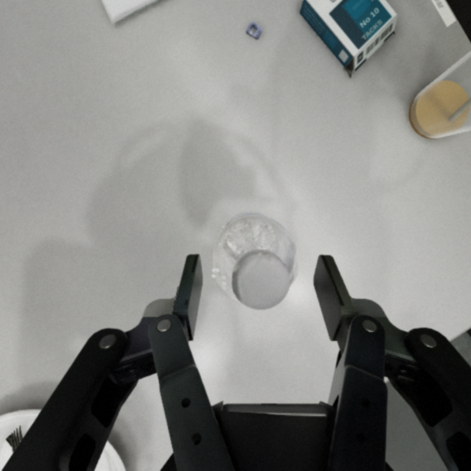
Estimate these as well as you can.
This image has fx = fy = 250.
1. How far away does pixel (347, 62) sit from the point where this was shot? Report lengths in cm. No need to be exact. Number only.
29
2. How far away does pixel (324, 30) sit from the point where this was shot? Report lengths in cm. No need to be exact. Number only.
29
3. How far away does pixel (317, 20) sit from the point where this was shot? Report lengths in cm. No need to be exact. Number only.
28
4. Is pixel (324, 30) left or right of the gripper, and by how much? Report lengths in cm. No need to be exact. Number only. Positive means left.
-8
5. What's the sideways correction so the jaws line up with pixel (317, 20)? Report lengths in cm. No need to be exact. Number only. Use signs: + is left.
-8
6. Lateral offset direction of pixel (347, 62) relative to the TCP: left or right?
right
